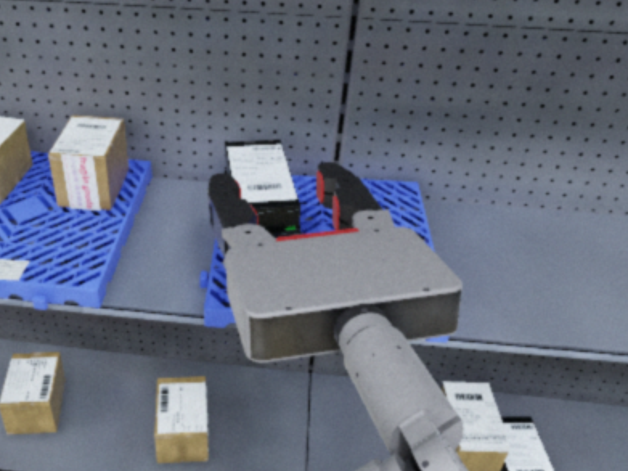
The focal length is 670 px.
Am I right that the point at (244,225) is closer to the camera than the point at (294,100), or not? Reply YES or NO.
YES

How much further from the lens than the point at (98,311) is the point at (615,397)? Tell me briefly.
Roughly 548 millimetres.

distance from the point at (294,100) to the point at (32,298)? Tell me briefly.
Best guess: 454 millimetres.

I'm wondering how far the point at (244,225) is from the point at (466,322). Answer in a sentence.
That's roughly 368 millimetres.

